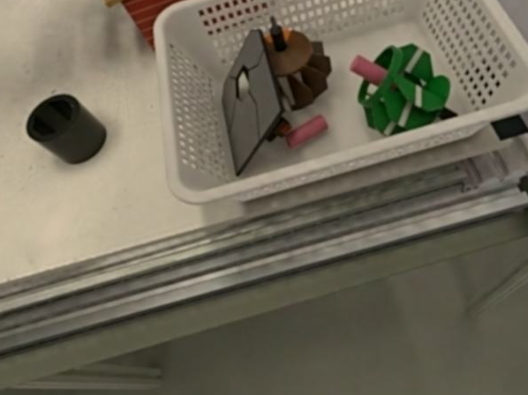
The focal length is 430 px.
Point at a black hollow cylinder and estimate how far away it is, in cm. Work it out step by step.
Position in the image: (74, 137)
Opposite edges: (46, 150), (87, 108)
Span in the image = sqrt((87 - 46)**2 + (150 - 108)**2) = 59 px
Real span ~ 6.9 cm
Depth = focal length * real span / span in the image = 430 * 6.9 / 59 = 50.3 cm
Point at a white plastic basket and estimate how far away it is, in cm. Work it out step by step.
Position in the image: (524, 86)
Opposite edges: (161, 119), (505, 13)
Span in the image = sqrt((505 - 161)**2 + (119 - 13)**2) = 360 px
Real span ~ 35.0 cm
Depth = focal length * real span / span in the image = 430 * 35.0 / 360 = 41.8 cm
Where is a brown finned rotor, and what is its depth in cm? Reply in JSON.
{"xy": [296, 47], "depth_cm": 47.2}
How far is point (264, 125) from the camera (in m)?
0.43
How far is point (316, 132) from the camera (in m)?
0.49
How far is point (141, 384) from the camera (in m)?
1.03
